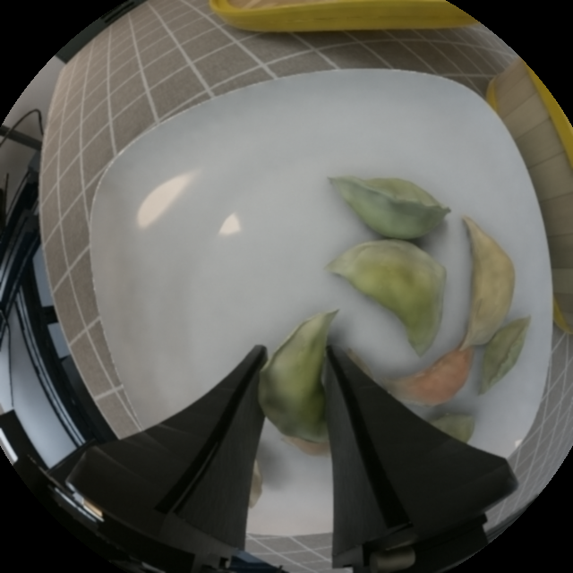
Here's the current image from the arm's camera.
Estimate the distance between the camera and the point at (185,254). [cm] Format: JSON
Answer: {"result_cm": 9.8}
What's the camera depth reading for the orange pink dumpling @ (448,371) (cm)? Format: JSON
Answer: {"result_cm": 7.6}
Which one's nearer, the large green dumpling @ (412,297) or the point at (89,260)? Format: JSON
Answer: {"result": "large green dumpling @ (412,297)"}
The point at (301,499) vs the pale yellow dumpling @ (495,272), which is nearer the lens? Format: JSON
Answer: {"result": "pale yellow dumpling @ (495,272)"}
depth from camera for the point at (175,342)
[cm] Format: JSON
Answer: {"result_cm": 10.0}
